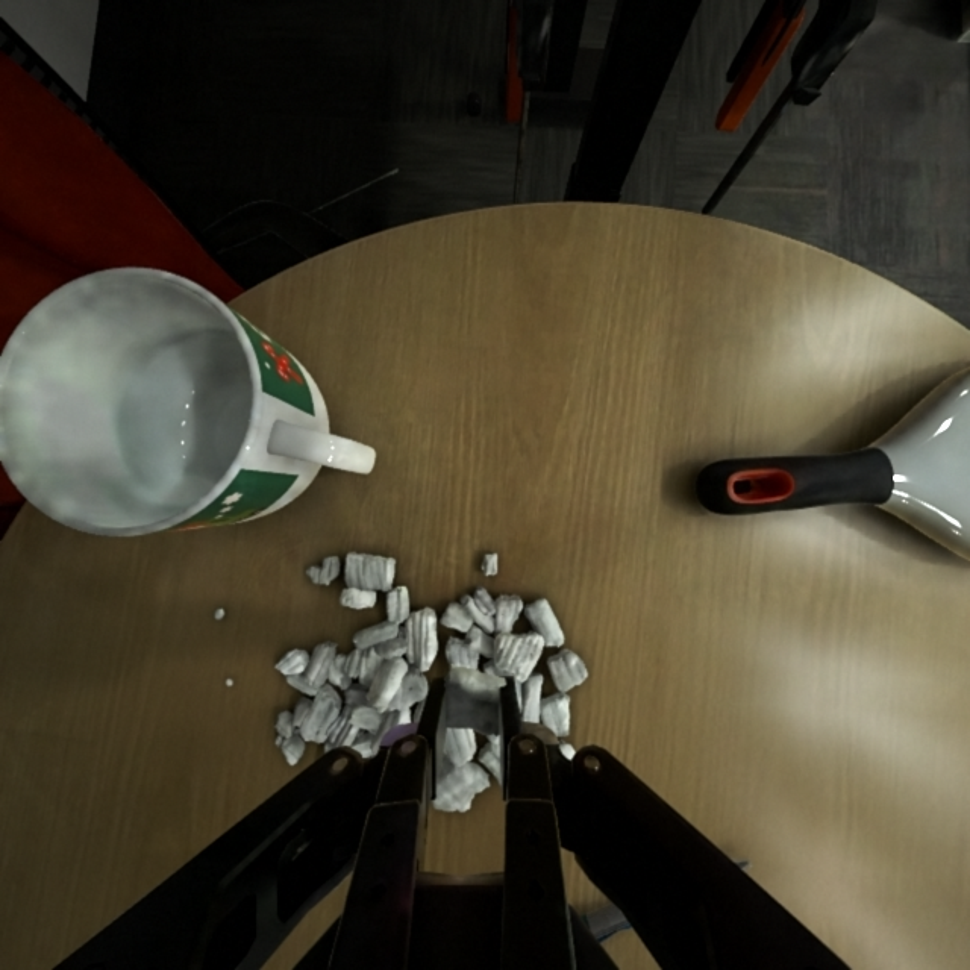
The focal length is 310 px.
Question: my fingertips and the white mug at pixel (99, 384): how far apart? Measure in mm.
Answer: Roughly 255 mm.

Question: What is the lateral distance, with direction, from the gripper tips to the utensil at pixel (934, 469)? Measure in mm.
Answer: Right 273 mm.

Question: From the tips of the fingers, how far forward along the approach axis is the utensil at pixel (934, 469)? Measure in mm.
Answer: Roughly 41 mm.

